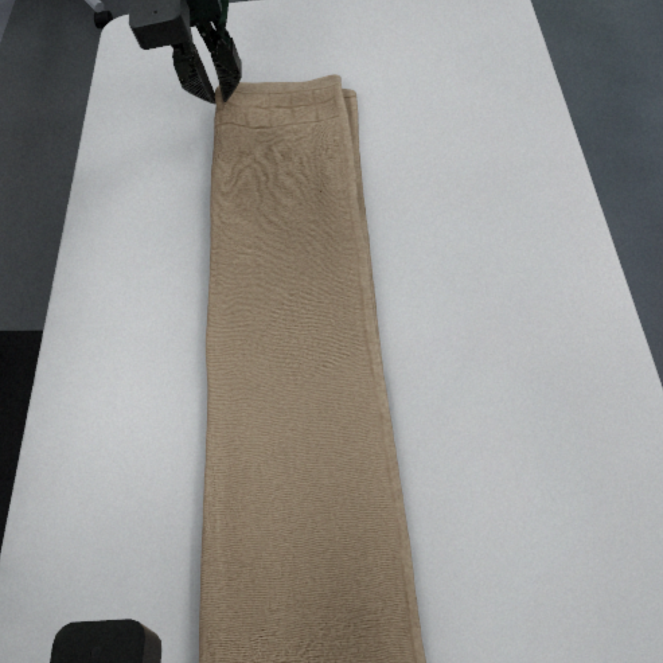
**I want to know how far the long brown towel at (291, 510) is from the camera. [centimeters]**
approx. 62.2 cm

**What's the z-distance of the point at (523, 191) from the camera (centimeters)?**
approx. 78.3 cm

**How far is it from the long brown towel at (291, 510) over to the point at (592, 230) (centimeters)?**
approx. 41.5 cm

